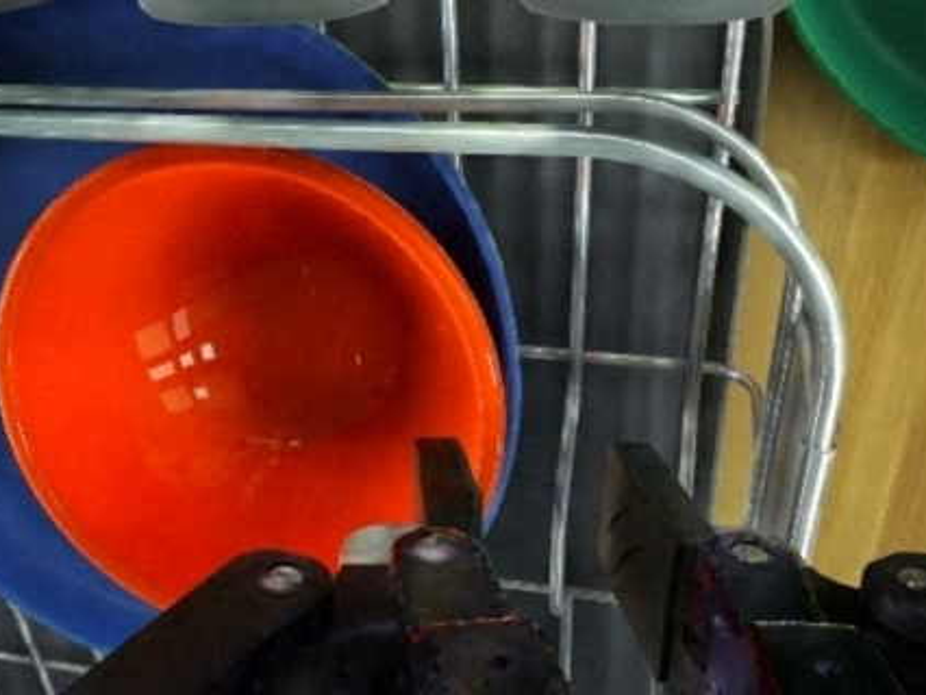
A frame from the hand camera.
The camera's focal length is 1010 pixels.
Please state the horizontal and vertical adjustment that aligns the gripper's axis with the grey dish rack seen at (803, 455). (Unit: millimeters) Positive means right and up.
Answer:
(+51, +1)
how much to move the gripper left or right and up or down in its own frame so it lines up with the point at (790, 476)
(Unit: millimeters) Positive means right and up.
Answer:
(+61, -16)
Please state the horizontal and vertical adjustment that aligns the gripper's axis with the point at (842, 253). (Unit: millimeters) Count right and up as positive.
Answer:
(+107, +14)
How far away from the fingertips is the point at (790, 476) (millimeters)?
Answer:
73
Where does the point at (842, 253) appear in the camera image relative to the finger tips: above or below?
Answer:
above
